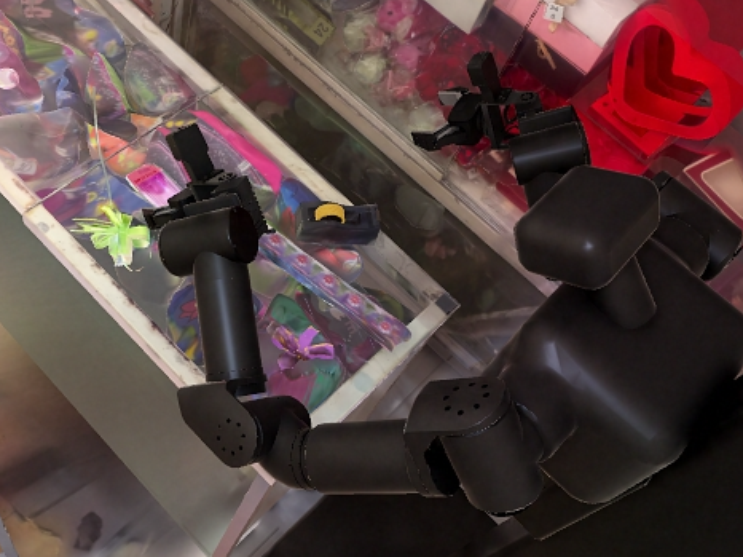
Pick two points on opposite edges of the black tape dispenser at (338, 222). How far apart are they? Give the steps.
Actual span ≈ 14.6 cm
Endpoints: (295, 220), (379, 225)
Span in pixels = sqrt((379 - 295)^2 + (225 - 220)^2) = 84 px
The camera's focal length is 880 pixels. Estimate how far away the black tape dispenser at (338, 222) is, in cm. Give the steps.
Depth = focal length * actual span / span in pixels = 880 * 14.6 / 84 = 153.0 cm
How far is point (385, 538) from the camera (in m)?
2.015
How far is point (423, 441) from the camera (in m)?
0.929
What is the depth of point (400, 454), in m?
0.974
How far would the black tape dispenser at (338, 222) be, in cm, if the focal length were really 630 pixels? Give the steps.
Depth = focal length * actual span / span in pixels = 630 * 14.6 / 84 = 109.5 cm
